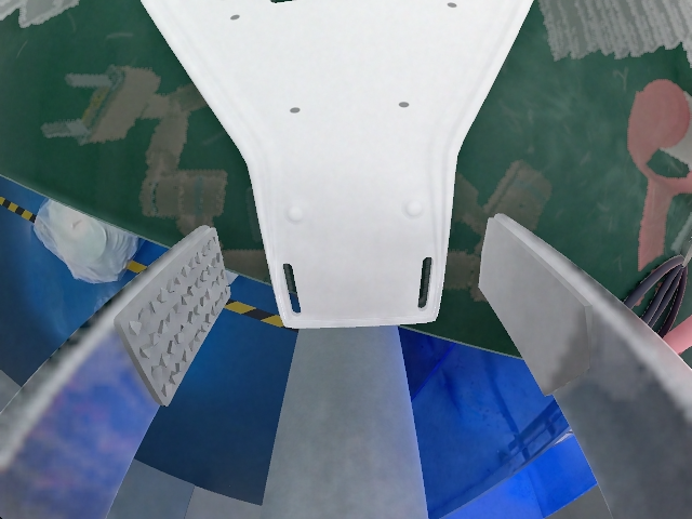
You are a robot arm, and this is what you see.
The point at 66,186 lies at roughly 4.2 in from the camera.
The segment joining the black handled scissors near 630,300 and the point at 165,127 has a length of 9.8 in.
The black handled scissors near 630,300 appears at a camera distance of 4.9 in.
The actual distance between the point at 35,160 and the point at 208,377 is close to 52.4 in.
